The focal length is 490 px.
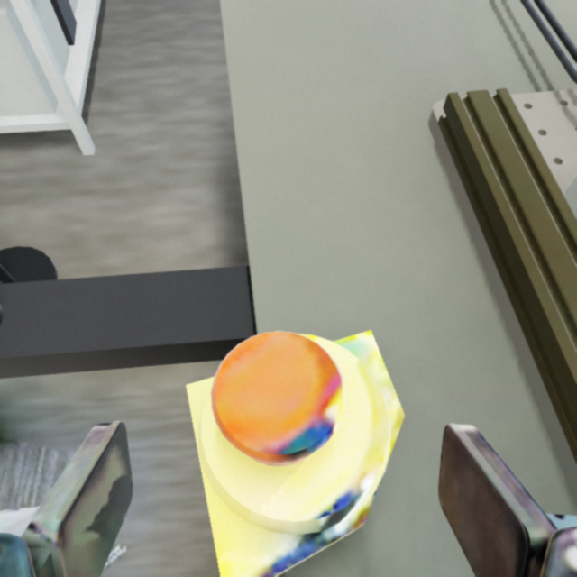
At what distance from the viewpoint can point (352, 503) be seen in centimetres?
16.2

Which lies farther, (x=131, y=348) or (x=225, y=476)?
(x=131, y=348)

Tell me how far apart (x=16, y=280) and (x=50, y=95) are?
528 mm

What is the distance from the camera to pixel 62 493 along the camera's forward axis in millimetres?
90

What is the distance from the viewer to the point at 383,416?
17.4 centimetres

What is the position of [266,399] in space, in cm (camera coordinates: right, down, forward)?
(-0.6, 3.3, 14.5)

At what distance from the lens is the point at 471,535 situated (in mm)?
99

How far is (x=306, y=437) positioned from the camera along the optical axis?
0.14 metres

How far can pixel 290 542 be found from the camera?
0.17 metres

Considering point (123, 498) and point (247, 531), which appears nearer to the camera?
point (123, 498)

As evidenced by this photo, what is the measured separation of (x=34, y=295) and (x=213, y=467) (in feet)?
0.64

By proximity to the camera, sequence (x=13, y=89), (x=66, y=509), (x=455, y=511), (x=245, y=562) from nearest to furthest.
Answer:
(x=66, y=509), (x=455, y=511), (x=245, y=562), (x=13, y=89)

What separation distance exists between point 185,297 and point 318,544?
0.17 meters

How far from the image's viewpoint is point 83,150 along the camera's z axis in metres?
1.43

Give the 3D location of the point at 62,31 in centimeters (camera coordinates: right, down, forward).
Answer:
(-67.9, -77.4, 148.7)

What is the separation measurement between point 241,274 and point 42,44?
1.14 m

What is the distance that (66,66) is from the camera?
1.48 metres

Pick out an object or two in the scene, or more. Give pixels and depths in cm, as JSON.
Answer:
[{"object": "emergency stop button", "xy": [260, 450], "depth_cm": 13.9}]
